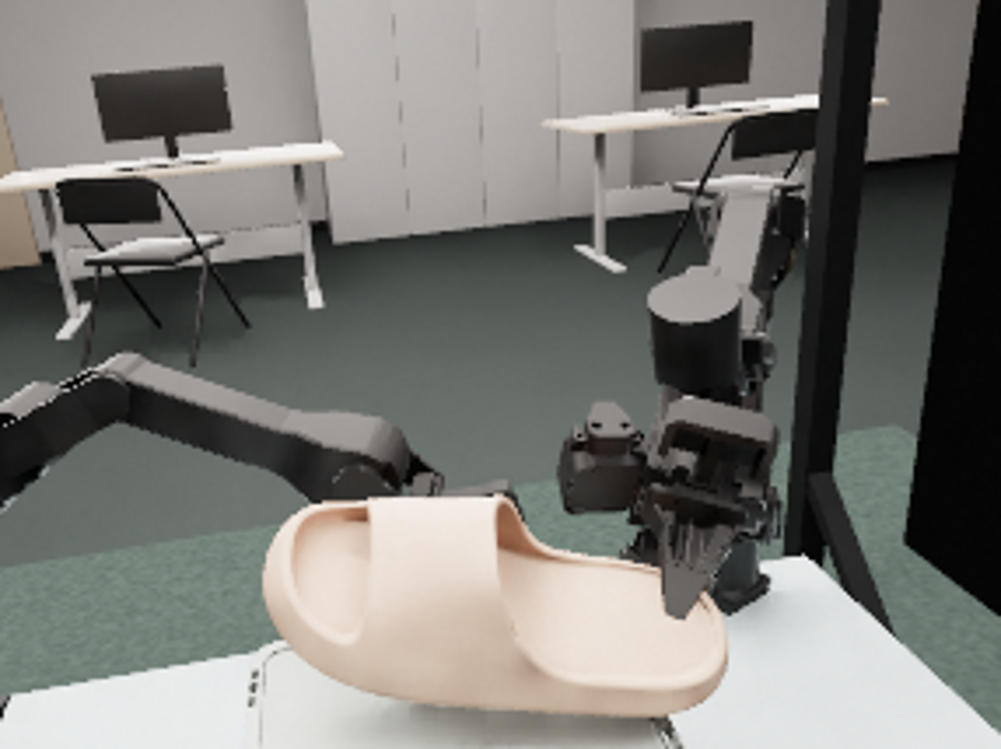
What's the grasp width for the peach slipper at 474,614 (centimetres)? 11.2 cm
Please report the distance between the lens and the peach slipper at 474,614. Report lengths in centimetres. 45.0 cm
